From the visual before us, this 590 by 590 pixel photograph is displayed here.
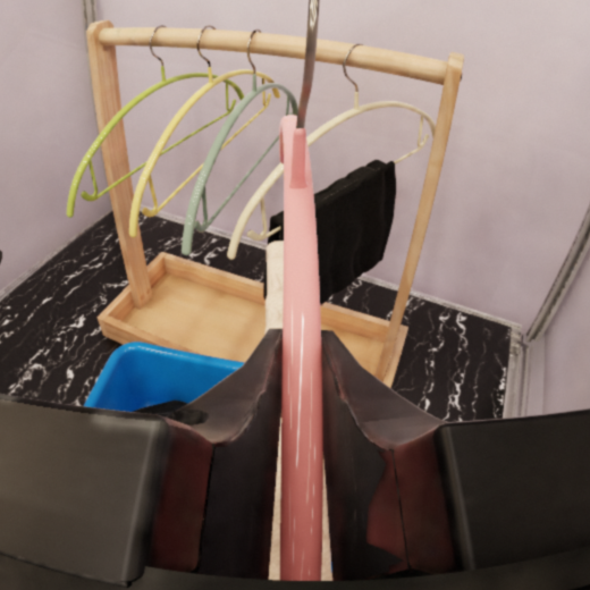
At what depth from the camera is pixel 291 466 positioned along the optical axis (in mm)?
113

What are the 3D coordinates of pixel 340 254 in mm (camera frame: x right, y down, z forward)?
(67, -59, 651)

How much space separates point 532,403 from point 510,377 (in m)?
0.080

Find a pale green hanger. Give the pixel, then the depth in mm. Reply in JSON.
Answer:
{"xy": [220, 137], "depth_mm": 482}

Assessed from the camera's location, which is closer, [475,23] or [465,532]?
[465,532]

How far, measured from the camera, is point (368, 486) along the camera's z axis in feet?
0.201

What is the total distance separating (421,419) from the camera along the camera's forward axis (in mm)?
73

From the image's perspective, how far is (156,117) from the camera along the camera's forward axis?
1046 millimetres

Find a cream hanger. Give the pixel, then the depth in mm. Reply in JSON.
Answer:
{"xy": [387, 104], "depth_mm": 546}

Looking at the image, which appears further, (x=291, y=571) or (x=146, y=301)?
(x=146, y=301)

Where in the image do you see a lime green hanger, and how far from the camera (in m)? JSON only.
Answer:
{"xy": [106, 132], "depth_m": 0.522}

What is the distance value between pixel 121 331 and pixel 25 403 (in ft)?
2.798

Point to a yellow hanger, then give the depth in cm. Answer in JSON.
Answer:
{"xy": [132, 227], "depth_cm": 51.7}

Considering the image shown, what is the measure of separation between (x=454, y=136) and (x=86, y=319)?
2.780 feet

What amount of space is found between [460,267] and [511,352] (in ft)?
0.750

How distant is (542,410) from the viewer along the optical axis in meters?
0.794

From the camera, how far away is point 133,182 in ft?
4.020

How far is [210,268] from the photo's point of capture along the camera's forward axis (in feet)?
3.143

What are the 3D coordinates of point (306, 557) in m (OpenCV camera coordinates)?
(0.003, 0.070, 0.105)

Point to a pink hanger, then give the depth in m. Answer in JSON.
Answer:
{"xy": [309, 443], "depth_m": 0.115}

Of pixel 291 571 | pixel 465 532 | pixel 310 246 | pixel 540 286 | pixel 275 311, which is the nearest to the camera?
pixel 465 532

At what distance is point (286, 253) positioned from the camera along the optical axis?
14.5cm
